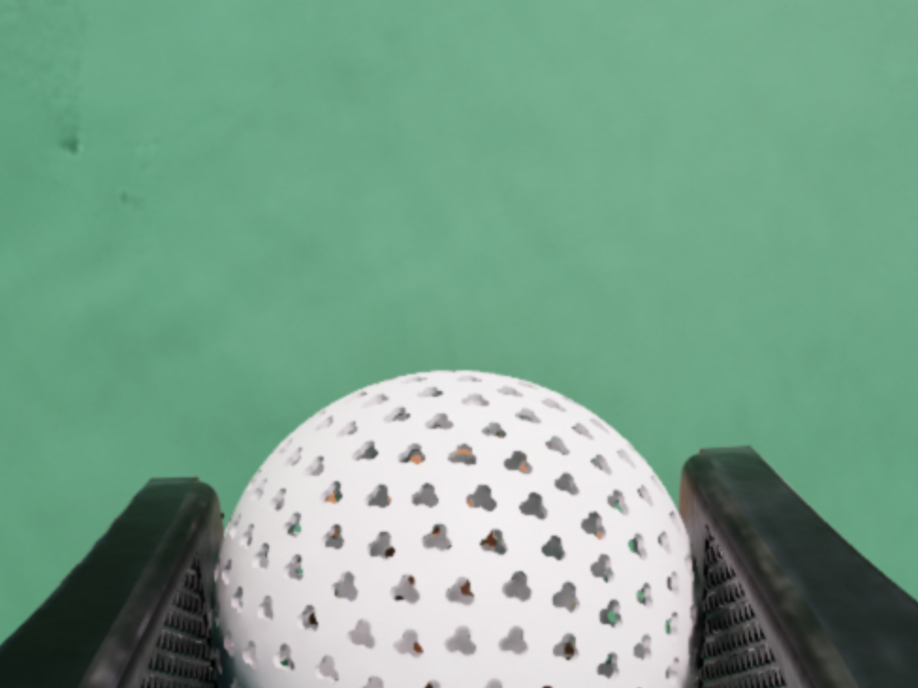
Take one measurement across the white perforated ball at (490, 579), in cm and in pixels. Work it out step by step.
Real size: about 3.7 cm
Edges: (213, 579), (699, 579)
Size in pixels = 699 - 213 = 486 px
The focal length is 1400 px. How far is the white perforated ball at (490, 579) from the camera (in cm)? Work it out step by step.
Depth = focal length * real size / size in pixels = 1400 * 3.7 / 486 = 10.7 cm
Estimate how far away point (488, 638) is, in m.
0.10
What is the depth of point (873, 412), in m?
0.19
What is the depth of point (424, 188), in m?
0.20
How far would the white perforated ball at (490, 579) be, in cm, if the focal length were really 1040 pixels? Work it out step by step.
Depth = focal length * real size / size in pixels = 1040 * 3.7 / 486 = 7.9 cm
